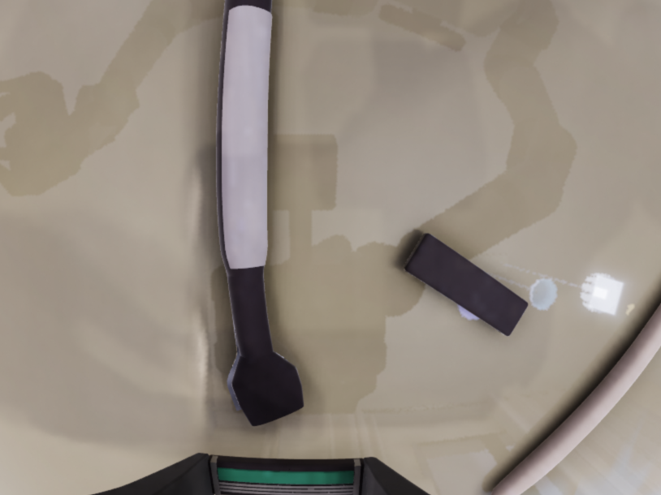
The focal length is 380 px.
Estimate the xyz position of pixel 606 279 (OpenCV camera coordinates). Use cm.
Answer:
(9.4, 1.1, 10.7)

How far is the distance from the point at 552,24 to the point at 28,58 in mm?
175

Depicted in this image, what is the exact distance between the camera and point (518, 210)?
4.03 inches

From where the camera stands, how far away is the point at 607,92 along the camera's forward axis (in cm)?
10.1

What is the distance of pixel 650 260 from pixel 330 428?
12.8 centimetres

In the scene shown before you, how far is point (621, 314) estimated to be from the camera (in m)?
0.11

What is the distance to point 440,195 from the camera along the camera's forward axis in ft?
0.33

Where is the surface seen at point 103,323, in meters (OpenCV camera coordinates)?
(-0.068, 0.023, 0.099)

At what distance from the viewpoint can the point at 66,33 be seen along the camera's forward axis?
90 mm

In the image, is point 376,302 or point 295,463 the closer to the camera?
point 295,463

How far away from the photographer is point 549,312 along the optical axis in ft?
0.35

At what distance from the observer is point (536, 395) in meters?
0.11

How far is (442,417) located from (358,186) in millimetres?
74

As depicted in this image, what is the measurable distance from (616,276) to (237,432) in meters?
0.14

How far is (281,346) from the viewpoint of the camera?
0.10 m
